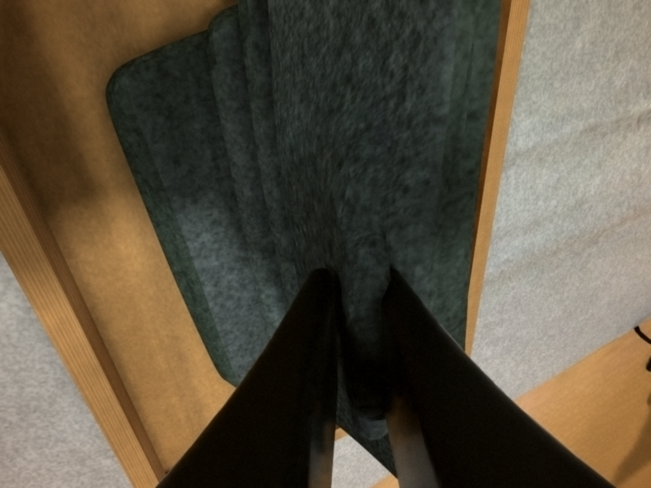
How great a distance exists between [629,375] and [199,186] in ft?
1.637

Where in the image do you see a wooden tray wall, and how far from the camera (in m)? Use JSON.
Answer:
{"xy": [54, 279], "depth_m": 0.110}

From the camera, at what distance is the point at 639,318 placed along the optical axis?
37.0cm

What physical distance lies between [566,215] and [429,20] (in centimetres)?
22.0

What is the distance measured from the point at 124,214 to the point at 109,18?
0.052 meters

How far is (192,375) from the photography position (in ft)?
0.550

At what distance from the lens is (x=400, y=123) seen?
7.3cm

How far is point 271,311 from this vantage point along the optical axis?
15.5 cm

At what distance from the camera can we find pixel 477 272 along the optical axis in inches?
7.47

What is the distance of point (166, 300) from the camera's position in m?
0.147

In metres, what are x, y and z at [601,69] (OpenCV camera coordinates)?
(0.130, -0.083, 0.204)

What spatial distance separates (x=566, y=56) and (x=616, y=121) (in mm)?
61

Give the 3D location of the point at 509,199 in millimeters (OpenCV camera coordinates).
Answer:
(93, -23, 218)

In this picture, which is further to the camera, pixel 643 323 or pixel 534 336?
pixel 643 323

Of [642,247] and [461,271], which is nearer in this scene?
[461,271]

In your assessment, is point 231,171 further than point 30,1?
Yes

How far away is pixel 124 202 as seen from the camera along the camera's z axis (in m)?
0.126

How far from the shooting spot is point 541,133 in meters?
0.203
